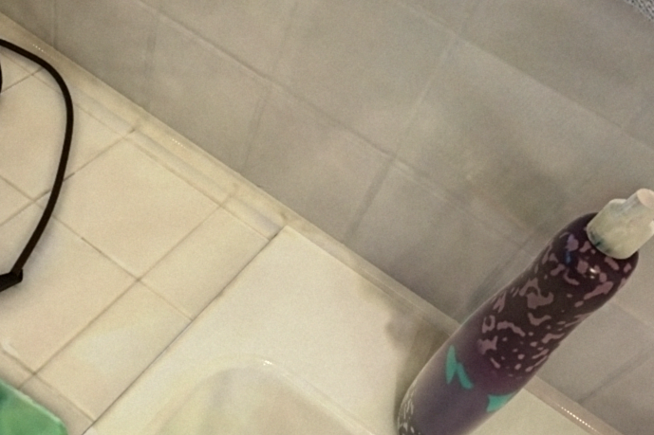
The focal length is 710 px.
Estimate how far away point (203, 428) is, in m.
0.589
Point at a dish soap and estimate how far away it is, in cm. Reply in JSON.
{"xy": [601, 239], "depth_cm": 36.2}
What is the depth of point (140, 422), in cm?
48.7
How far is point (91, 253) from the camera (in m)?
0.561
